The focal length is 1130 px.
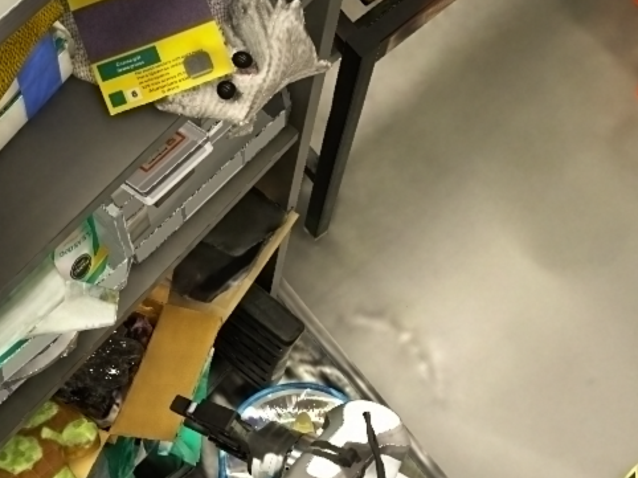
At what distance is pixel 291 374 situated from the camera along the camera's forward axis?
248.1cm

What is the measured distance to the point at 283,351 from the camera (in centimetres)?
209.2

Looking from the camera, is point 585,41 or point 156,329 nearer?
point 156,329

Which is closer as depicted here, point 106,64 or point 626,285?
point 106,64

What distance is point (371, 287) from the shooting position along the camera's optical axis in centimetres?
256.3

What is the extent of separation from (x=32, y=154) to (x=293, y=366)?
60.11 inches

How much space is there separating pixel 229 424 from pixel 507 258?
137.9 centimetres

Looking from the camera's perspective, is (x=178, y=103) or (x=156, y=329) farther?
(x=156, y=329)

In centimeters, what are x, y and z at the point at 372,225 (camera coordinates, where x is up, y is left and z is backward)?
(3.1, -12.5, -261.4)

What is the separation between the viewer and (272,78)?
41.74 inches

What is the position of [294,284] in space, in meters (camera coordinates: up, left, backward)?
(-0.102, 0.054, -2.550)

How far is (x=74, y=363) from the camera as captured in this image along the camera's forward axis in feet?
4.41

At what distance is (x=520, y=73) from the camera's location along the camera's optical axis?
2.78 metres

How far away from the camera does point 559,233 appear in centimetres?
264.9

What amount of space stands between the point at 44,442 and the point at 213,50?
72.7 centimetres

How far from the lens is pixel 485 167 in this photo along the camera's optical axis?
2689 millimetres

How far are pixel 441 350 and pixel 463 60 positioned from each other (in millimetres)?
740

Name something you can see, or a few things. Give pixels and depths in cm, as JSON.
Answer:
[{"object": "grey knitted animal", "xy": [246, 23], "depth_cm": 102.7}, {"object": "sandpaper pack", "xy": [144, 50], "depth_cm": 103.7}]
